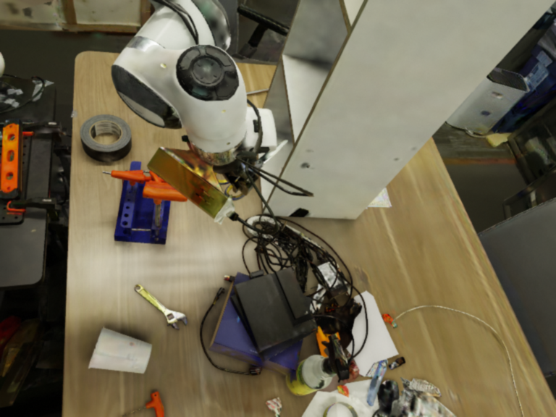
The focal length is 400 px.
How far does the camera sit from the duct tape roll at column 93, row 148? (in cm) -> About 105.7 cm from the camera.
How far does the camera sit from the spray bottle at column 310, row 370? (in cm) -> About 83.5 cm from the camera.
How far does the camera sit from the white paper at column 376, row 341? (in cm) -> About 105.0 cm from the camera.
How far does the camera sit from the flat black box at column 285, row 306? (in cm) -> About 91.8 cm from the camera.
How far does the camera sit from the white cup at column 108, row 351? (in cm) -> About 80.8 cm from the camera.
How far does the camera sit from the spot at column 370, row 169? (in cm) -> About 99.8 cm from the camera.
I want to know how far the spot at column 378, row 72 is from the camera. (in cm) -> It's roughly 72.1 cm from the lens.
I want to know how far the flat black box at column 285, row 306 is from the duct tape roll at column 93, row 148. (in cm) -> Approximately 64.1 cm.
